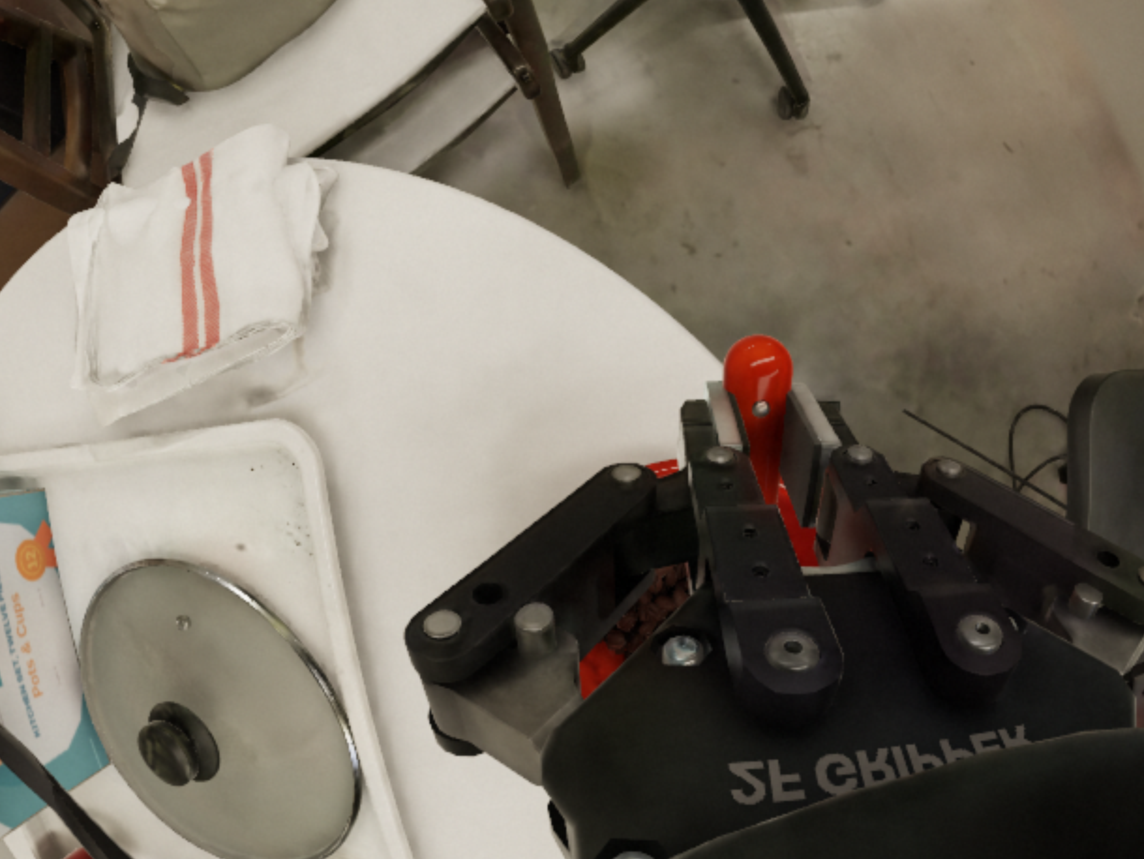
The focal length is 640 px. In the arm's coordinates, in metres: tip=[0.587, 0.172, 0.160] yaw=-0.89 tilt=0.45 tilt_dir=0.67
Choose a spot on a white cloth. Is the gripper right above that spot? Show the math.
White cloth: at (301, 222)
Where the gripper would land: (689, 408)
Offset right in the picture ≈ -0.211 m
Offset up in the picture ≈ 0.103 m
Picture right, in the arm's axes = (cos(yaw), sin(yaw)) = (cos(-0.89), sin(-0.89)) = (0.629, -0.777)
Picture up, in the arm's axes = (-sin(yaw), cos(yaw)) = (0.777, 0.629)
Move = offset right * picture right + offset up * picture up = -0.211 * (0.629, -0.777) + 0.103 * (0.777, 0.629) = (-0.053, 0.229) m
Target = tip + move = (0.587, 0.172) + (-0.053, 0.229) = (0.534, 0.401) m
Distance to move = sqrt((-0.053)^2 + 0.229^2) = 0.235 m
Lined up (within 0.02 m)? 0.235 >= 0.02, so no
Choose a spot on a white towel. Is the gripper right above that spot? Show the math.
White towel: at (203, 265)
Where the gripper would land: (689, 408)
Offset right in the picture ≈ -0.269 m
Offset up in the picture ≈ 0.081 m
Picture right, in the arm's axes = (cos(yaw), sin(yaw)) = (cos(-0.89), sin(-0.89)) = (0.629, -0.777)
Picture up, in the arm's axes = (-sin(yaw), cos(yaw)) = (0.777, 0.629)
Move = offset right * picture right + offset up * picture up = -0.269 * (0.629, -0.777) + 0.081 * (0.777, 0.629) = (-0.106, 0.260) m
Target = tip + move = (0.587, 0.172) + (-0.106, 0.260) = (0.481, 0.432) m
Distance to move = sqrt((-0.106)^2 + 0.260^2) = 0.281 m
Lined up (within 0.02 m)? 0.281 >= 0.02, so no
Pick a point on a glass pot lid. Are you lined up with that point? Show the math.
Glass pot lid: at (270, 713)
Where the gripper would land: (689, 408)
Offset right in the picture ≈ -0.249 m
Offset up in the picture ≈ -0.186 m
Picture right, in the arm's axes = (cos(yaw), sin(yaw)) = (cos(-0.89), sin(-0.89)) = (0.629, -0.777)
Picture up, in the arm's axes = (-sin(yaw), cos(yaw)) = (0.777, 0.629)
Move = offset right * picture right + offset up * picture up = -0.249 * (0.629, -0.777) + (-0.186) * (0.777, 0.629) = (-0.301, 0.076) m
Target = tip + move = (0.587, 0.172) + (-0.301, 0.076) = (0.286, 0.248) m
Distance to move = sqrt((-0.301)^2 + 0.076^2) = 0.310 m
Lined up (within 0.02 m)? 0.310 >= 0.02, so no
